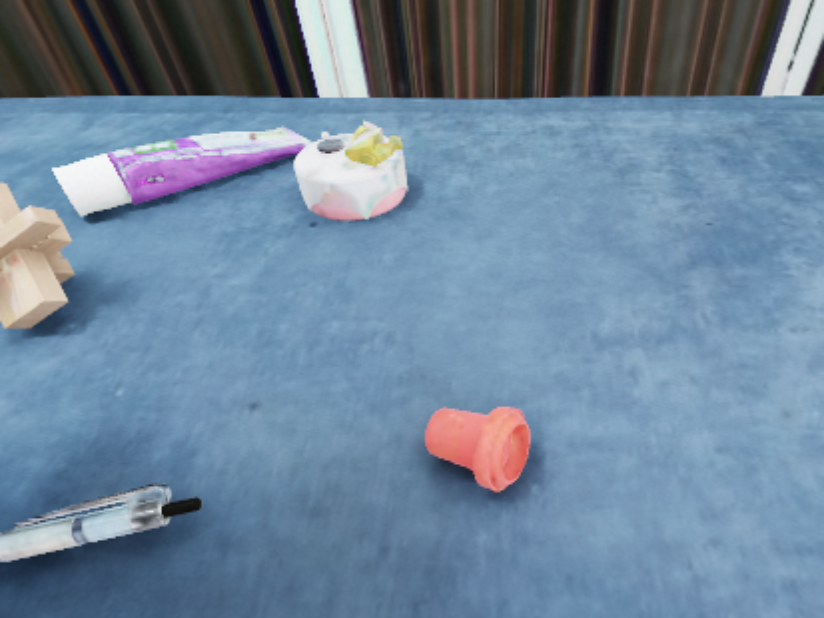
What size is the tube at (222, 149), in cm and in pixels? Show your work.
True size ≈ 13.1 cm
Endpoints: (120, 179), (291, 130)
Size in the image = sqrt((291 - 120)^2 + (179 - 130)^2) = 178 px
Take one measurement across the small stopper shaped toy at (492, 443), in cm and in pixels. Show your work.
True size ≈ 3.9 cm
Endpoints: (433, 414), (525, 460)
Size in the image = sqrt((525 - 433)^2 + (460 - 414)^2) = 103 px
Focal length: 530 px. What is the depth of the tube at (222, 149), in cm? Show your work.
Depth = focal length * true size / size in the image = 530 * 13.1 / 178 = 39.0 cm
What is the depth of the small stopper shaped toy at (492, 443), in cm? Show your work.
Depth = focal length * true size / size in the image = 530 * 3.9 / 103 = 20.1 cm
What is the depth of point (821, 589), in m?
0.174
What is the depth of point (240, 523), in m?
0.197
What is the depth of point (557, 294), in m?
0.287
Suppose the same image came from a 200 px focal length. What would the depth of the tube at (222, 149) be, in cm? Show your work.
Depth = focal length * true size / size in the image = 200 * 13.1 / 178 = 14.7 cm
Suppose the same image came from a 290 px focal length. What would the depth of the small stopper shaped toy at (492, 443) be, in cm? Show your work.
Depth = focal length * true size / size in the image = 290 * 3.9 / 103 = 11.0 cm
